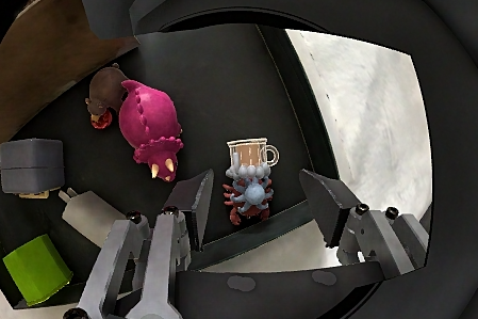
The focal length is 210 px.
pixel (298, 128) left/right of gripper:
right
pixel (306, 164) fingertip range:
5.9 centimetres
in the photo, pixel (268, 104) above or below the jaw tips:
above
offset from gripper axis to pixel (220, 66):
left: 2.6 centimetres / up: 7.0 centimetres
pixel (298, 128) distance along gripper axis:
4.4 centimetres
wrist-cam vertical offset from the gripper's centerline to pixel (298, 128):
up: 2.2 centimetres
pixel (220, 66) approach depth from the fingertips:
4.5 centimetres
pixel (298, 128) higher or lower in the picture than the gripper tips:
higher
